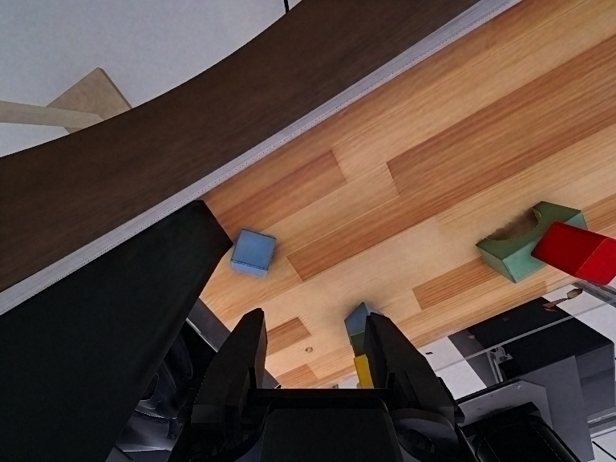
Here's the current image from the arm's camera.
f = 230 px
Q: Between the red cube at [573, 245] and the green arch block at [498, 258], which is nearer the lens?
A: The red cube.
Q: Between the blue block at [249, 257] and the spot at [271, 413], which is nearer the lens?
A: The spot at [271, 413].
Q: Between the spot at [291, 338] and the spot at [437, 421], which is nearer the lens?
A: The spot at [437, 421].
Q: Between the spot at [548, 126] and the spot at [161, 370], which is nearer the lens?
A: The spot at [548, 126].
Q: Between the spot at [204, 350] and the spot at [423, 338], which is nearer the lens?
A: The spot at [423, 338].
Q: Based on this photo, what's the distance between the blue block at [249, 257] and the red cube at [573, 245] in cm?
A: Approximately 21.9 centimetres.
